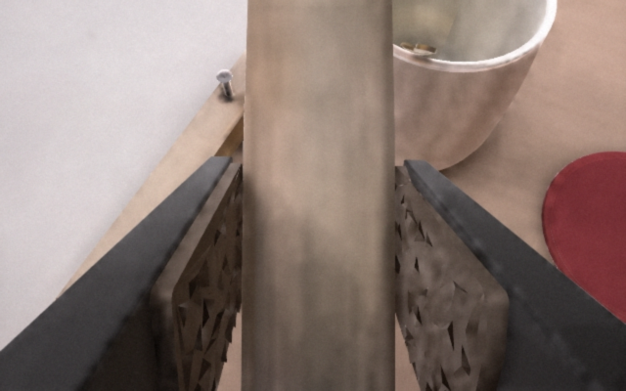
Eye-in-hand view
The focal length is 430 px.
- What's the distance to the gold teaspoon at pixel (427,50) from the camera position (metres)?
- It's roughly 0.138 metres from the lens.
- I need to know which is nearer the camera, the spot at pixel (480,201) or the spot at pixel (350,224).
- The spot at pixel (350,224) is closer to the camera.
- How far back from the lens is the spot at pixel (319,267) (metres)?
- Depth: 0.072 metres.
- In terms of depth, which comes first from the camera: the spot at pixel (416,384) or the spot at pixel (438,66)?
- The spot at pixel (438,66).
- How far into the scene is the spot at pixel (206,186), counting from the camera (metres)?
- Approximately 0.064 metres.
- The gold teaspoon at pixel (427,50) and the spot at pixel (350,224): distance (metres)?
- Straight line: 0.088 metres.
- distance camera the spot at pixel (499,32)
Report lengths in metres.
- 0.203 metres or so.
